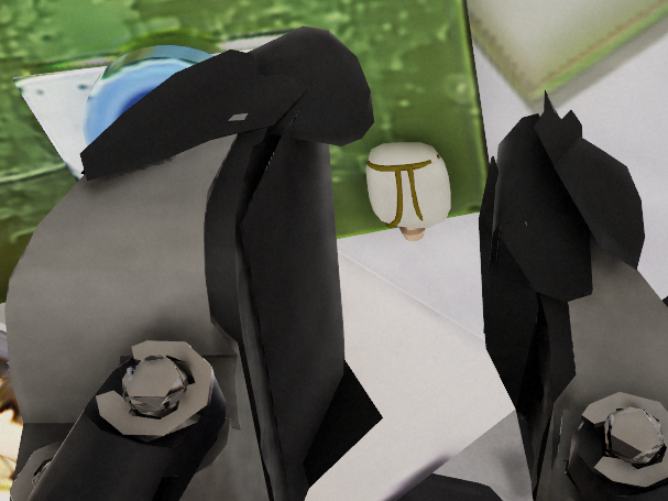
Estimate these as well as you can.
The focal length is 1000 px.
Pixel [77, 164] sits 3 inches from the gripper's fingertips.
